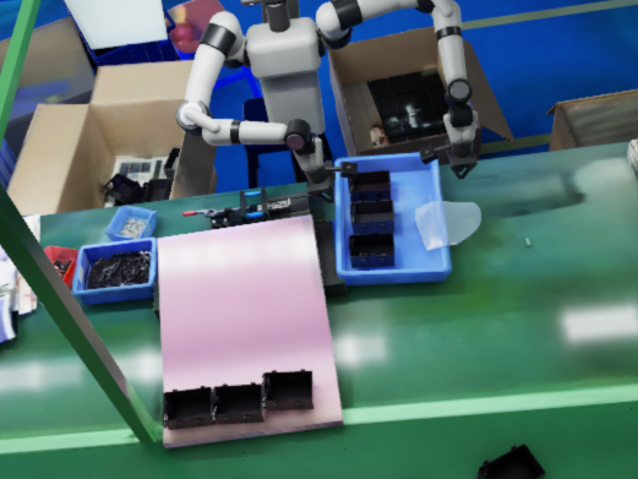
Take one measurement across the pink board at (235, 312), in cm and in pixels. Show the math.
True span ≈ 58.8 cm
Opposite edges: (223, 228), (254, 437)
Apparent span = √((254 - 223)² + (437 - 228)²) = 211 px
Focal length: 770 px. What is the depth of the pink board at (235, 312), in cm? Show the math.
Depth = focal length × true span / apparent span = 770 × 58.8 / 211 = 214.6 cm
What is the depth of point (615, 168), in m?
2.262
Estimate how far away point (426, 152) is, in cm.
206.5
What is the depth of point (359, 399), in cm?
193.6
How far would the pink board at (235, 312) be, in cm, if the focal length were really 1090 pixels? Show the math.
Depth = focal length × true span / apparent span = 1090 × 58.8 / 211 = 303.8 cm
